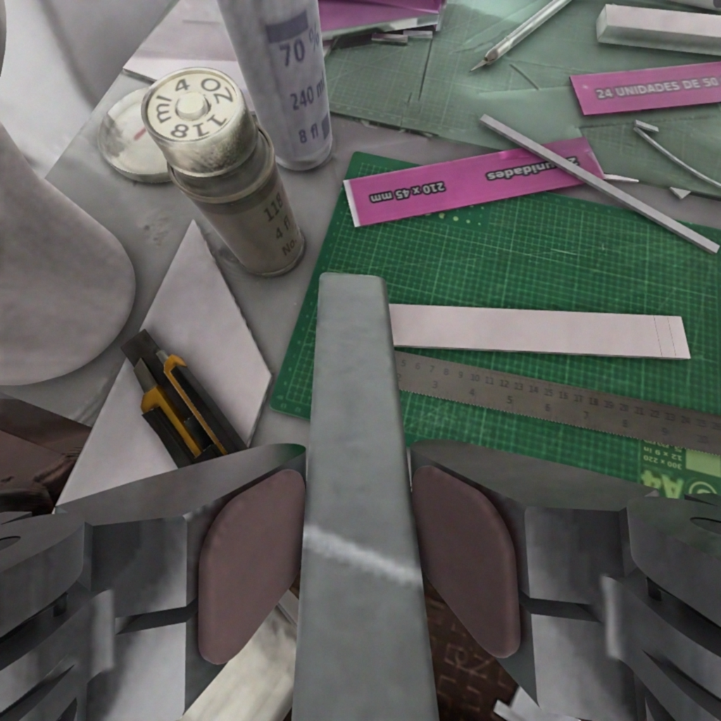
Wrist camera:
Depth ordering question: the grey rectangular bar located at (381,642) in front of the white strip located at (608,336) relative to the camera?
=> yes
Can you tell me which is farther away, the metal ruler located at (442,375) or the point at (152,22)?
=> In this photo, of the metal ruler located at (442,375) and the point at (152,22), the more distant one is the point at (152,22).
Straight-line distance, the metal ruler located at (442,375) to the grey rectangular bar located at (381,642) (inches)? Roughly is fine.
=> As the crow flies, the metal ruler located at (442,375) to the grey rectangular bar located at (381,642) is 5 in.
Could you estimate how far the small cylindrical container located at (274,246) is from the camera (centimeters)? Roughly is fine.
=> From where the picture was taken, the small cylindrical container located at (274,246) is about 16 cm away.
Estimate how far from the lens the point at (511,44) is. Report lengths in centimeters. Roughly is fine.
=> From the lens, the point at (511,44) is about 23 cm away.
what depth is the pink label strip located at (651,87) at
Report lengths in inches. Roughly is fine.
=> The pink label strip located at (651,87) appears at a camera distance of 9 in.
